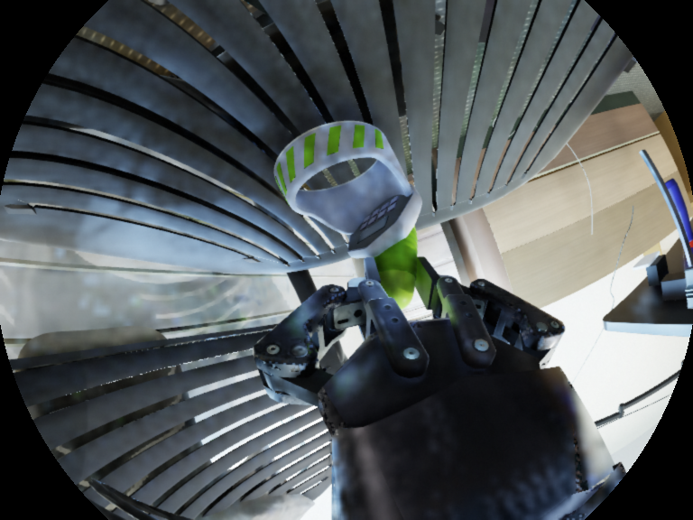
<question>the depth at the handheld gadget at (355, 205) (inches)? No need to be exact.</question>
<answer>approximately 8 inches</answer>
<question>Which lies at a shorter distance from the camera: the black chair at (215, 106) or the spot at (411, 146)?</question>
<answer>the black chair at (215, 106)</answer>
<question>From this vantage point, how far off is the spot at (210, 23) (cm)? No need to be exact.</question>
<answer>approximately 5 centimetres</answer>
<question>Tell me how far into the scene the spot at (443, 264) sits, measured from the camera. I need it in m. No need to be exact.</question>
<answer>approximately 1.05 metres</answer>
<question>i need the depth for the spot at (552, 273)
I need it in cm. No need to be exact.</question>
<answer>approximately 71 centimetres</answer>
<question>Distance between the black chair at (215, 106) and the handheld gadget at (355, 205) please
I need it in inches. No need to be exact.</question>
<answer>approximately 5 inches</answer>
